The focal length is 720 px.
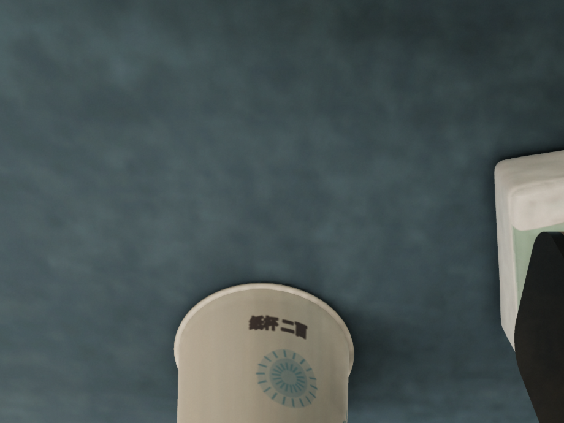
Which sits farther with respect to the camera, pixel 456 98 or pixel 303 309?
pixel 303 309

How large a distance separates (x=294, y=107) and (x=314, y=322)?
0.08 meters

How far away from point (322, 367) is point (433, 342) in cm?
5.9

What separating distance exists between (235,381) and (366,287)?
0.215 ft

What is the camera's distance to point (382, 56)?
22.8 centimetres

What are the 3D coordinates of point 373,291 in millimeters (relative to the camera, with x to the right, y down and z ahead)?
(35, 31, 278)

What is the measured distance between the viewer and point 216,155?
0.25 meters

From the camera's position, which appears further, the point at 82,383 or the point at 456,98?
the point at 82,383

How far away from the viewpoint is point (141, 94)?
0.23m

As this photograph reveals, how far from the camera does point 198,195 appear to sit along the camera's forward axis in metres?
0.26

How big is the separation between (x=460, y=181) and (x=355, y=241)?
4.4cm

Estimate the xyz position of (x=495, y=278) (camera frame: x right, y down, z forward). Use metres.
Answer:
(0.081, 0.025, 0.275)

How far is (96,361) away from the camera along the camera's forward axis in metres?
0.30

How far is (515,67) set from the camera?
23.0 centimetres

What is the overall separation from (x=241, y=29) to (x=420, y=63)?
57mm

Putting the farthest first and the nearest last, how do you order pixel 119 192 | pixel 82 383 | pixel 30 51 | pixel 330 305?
pixel 82 383
pixel 330 305
pixel 119 192
pixel 30 51

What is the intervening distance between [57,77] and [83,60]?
0.01m

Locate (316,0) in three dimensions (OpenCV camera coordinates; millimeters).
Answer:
(10, -64, 218)

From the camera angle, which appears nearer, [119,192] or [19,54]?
[19,54]

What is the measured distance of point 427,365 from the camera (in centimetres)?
29.9

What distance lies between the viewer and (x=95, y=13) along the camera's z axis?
8.67 inches

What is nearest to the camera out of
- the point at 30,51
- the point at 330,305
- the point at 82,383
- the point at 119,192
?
the point at 30,51

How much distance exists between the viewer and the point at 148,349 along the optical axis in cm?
29.4
